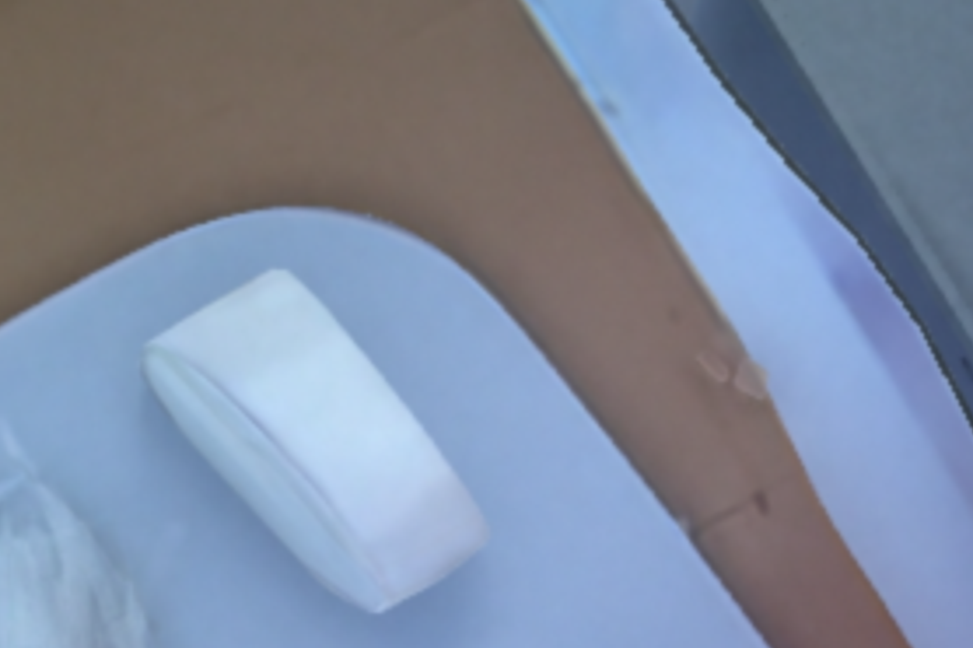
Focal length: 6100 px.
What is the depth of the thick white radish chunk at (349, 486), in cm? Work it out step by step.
Real span ≈ 6.5 cm
Edge pixels: (201, 308), (431, 584)
Span in the image = √((431 - 201)² + (584 - 308)²) = 359 px
Distance from the camera = focal length × real span / span in the image = 6100 × 6.5 / 359 = 110.4 cm
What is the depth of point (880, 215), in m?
1.657
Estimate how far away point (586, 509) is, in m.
1.143
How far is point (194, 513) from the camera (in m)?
1.139
